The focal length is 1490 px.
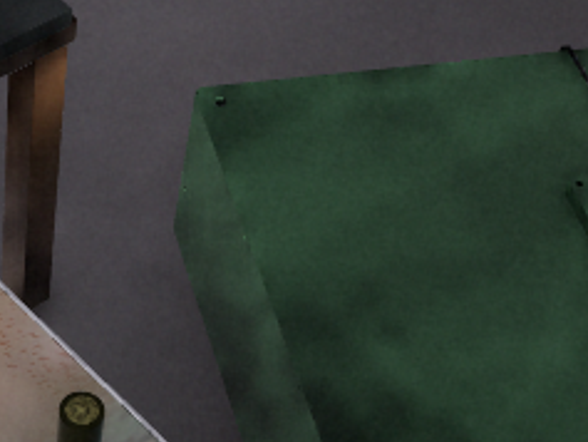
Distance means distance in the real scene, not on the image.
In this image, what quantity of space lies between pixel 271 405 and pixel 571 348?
252 millimetres

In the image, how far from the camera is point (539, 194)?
4.429 feet

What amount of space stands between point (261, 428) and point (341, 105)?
12.18 inches

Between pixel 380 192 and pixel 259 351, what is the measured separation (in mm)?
180

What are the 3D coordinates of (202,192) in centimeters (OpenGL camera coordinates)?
(-8.5, 2.6, -137.7)

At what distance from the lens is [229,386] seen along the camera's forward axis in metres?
1.370

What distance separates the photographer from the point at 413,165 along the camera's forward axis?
1.348m

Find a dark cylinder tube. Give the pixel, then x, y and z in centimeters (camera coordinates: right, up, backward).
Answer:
(80,415), at (-11.4, -10.4, -79.5)

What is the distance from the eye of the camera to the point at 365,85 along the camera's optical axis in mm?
1407

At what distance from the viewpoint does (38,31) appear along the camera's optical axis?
1.180 meters

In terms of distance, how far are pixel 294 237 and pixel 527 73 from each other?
1.094 ft

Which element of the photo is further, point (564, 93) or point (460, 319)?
point (564, 93)

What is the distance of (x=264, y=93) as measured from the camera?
1377 mm

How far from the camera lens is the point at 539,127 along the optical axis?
4.620 ft

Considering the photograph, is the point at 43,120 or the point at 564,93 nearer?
the point at 43,120

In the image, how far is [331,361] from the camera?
1.190 m

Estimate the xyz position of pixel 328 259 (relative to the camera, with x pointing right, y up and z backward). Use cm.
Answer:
(2.9, -3.2, -125.9)
